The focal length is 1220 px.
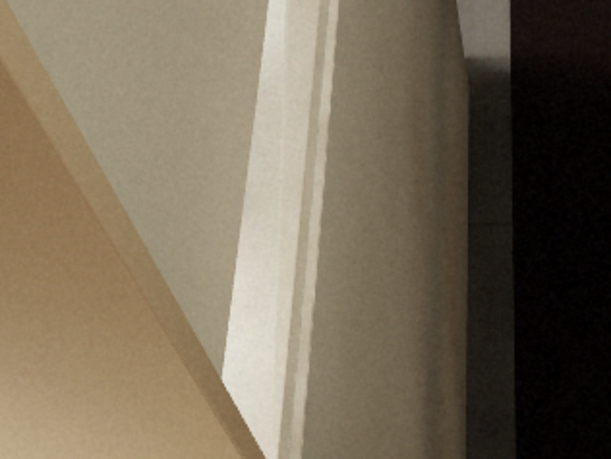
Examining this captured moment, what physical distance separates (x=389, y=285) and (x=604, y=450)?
16.41 inches

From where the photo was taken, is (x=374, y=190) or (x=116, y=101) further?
(x=374, y=190)

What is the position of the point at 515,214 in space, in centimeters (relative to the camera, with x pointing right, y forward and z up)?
(18.0, 105.8, 1.3)

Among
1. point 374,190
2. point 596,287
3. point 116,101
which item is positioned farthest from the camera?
point 596,287

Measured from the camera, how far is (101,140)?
29.2 cm

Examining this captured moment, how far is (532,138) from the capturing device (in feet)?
3.61

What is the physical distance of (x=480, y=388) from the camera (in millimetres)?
977

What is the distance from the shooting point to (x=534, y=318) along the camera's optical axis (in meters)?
1.00

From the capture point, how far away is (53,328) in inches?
10.65

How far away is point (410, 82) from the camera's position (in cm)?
69.3

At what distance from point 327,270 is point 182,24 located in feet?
0.36

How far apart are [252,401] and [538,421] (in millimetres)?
610

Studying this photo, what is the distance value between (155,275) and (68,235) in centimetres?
3.0

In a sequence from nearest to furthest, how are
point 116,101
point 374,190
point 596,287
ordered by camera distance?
1. point 116,101
2. point 374,190
3. point 596,287

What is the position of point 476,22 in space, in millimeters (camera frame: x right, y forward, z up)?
(165, 1201, 199)

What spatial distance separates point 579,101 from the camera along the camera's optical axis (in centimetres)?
111.2

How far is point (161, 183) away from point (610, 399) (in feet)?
2.24

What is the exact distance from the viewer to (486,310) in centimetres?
101.7

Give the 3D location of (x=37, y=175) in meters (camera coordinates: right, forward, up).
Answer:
(-0.049, 0.222, 0.010)

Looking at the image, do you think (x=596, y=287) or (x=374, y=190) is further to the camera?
(x=596, y=287)

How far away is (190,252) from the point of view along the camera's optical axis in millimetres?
357

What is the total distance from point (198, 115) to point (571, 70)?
81.7 centimetres

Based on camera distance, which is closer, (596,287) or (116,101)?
(116,101)
